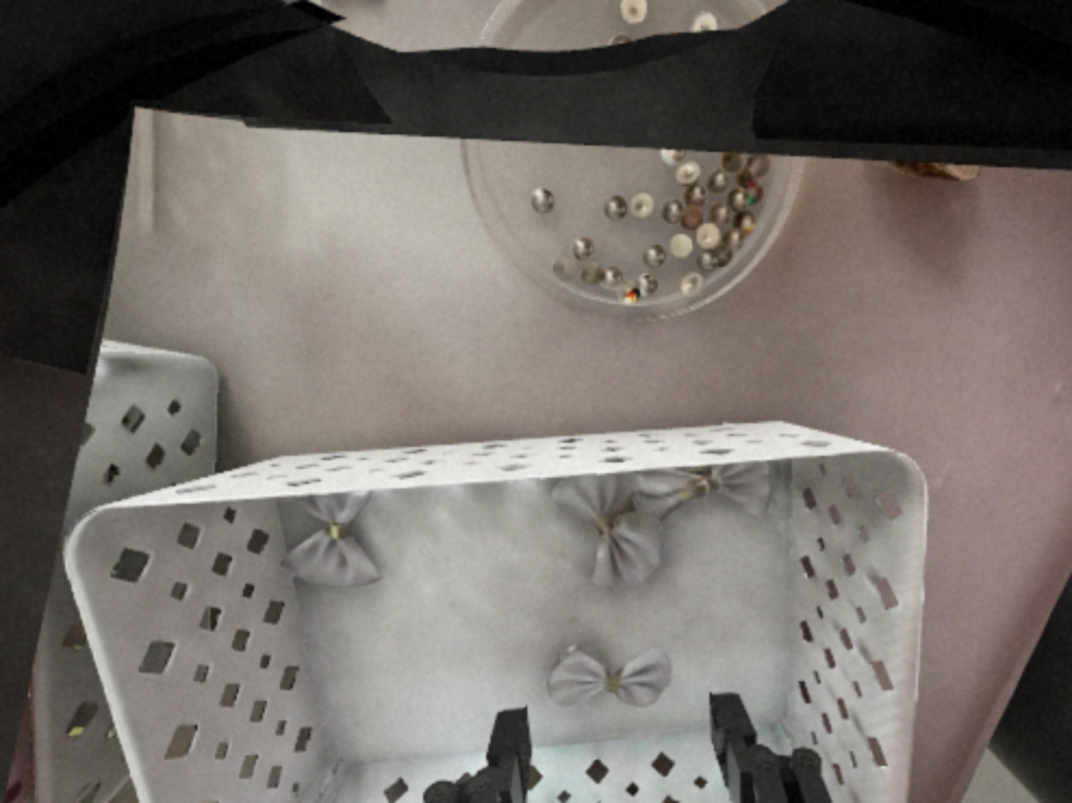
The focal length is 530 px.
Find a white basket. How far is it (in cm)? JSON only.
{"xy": [480, 511], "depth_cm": 17.7}
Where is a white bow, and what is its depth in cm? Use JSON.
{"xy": [333, 545], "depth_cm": 17.1}
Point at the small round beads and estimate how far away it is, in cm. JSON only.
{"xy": [747, 179], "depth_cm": 15.6}
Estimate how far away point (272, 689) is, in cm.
16.6
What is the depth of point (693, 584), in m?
0.188
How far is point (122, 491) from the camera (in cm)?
13.1
